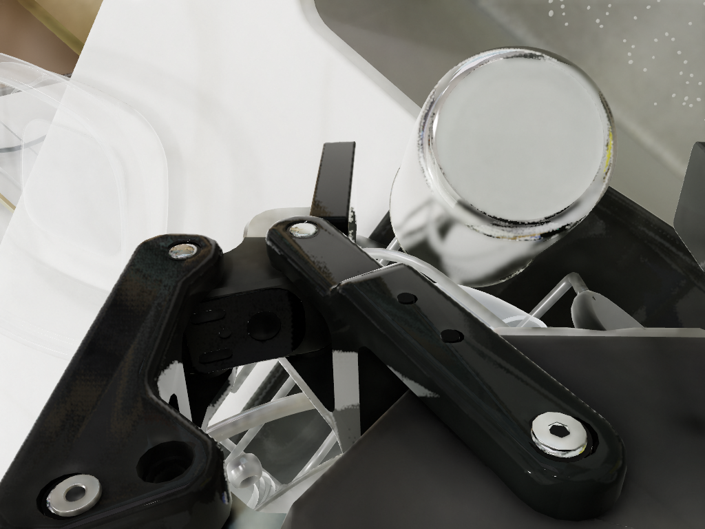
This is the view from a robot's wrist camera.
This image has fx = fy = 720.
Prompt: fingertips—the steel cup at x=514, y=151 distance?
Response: 0.030 meters

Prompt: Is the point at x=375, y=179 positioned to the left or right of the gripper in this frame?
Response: Left

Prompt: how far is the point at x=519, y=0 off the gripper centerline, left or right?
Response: 0.072 meters to the right

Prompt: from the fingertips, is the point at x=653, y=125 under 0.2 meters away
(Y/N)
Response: N

